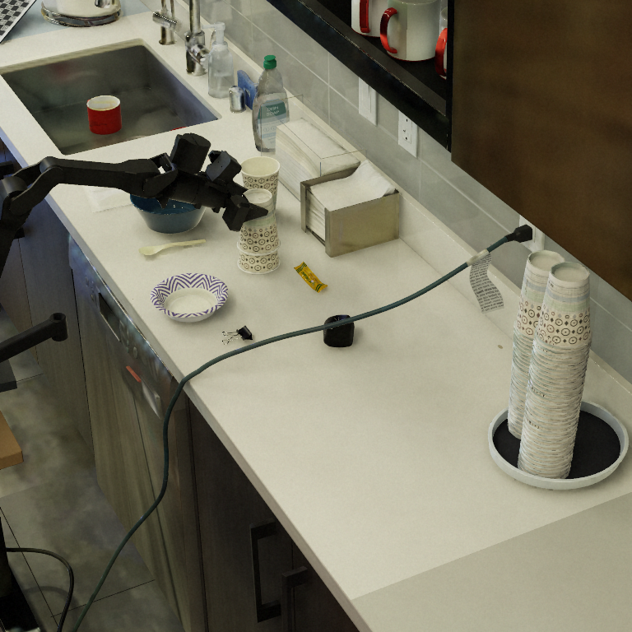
1. How far is the napkin holder seen at column 379, row 228 from me, looking through this camera?
3.00 m from the camera.
2. How far away from the viewer does the patterned paper bowl seen at column 171, row 297 sit?
The depth is 2.86 m.
3. In this image, is the shallow oval tray seen at column 591, row 436 over 1 m away from the camera?
yep
4. I'd like to know which is nearer the camera: pixel column 298, row 242 or the clear soap dispenser bottle seen at column 218, row 71.
Pixel column 298, row 242 is nearer the lens.
5. Say whether pixel column 462, row 398 sits closer to the lens than pixel column 432, row 53 does.
nope
6. Does pixel column 322, row 507 appear closer to the camera than pixel column 410, row 325 in this picture?
yep
